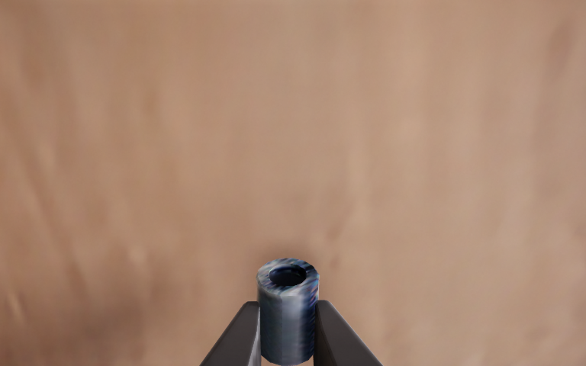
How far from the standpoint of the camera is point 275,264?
11.1 centimetres

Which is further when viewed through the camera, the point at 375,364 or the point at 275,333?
the point at 275,333

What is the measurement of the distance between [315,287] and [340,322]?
0.036 ft

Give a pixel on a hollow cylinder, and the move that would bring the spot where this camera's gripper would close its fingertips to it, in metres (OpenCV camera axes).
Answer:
(285, 332), offset (0.000, 0.000, -0.008)

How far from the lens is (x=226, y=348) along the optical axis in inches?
3.36

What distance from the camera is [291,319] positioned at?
105 mm

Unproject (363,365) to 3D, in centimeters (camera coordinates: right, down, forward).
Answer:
(1.0, 2.7, 7.9)

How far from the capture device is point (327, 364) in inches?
3.38

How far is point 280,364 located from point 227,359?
0.104ft

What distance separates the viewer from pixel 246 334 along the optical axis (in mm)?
91

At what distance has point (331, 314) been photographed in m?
0.10

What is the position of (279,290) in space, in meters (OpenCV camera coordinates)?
(-0.003, 0.021, 0.103)

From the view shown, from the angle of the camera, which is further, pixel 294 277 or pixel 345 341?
pixel 294 277

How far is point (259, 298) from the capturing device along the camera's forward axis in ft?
0.35

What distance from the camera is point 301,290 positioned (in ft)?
0.34
